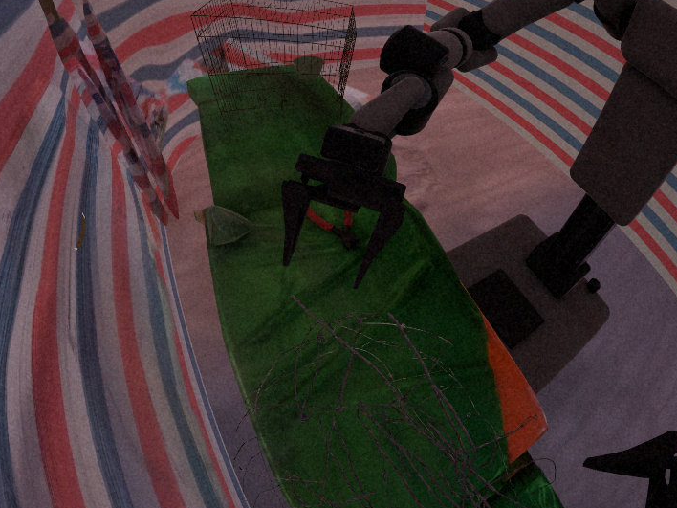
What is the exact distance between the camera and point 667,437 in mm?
153

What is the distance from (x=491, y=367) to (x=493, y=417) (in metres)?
0.09

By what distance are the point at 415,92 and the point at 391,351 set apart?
419 millimetres

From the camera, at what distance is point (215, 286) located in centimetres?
63.7

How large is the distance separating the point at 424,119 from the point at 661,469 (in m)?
0.39

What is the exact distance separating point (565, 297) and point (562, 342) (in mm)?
156

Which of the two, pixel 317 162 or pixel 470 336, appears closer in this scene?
pixel 317 162

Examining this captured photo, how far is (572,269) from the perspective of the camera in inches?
31.62

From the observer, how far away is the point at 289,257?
0.33 metres

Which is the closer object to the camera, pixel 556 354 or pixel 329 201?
pixel 329 201

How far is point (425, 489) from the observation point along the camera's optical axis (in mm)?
438

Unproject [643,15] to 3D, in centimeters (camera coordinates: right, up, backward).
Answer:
(45.6, 36.6, -30.2)

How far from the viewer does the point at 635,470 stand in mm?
179

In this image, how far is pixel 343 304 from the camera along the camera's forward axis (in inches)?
24.68

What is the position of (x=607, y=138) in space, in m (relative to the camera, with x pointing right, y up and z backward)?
(0.486, 0.214, -0.487)

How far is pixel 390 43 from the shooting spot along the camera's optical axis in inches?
12.59

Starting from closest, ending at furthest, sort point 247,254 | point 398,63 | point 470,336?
point 398,63, point 470,336, point 247,254
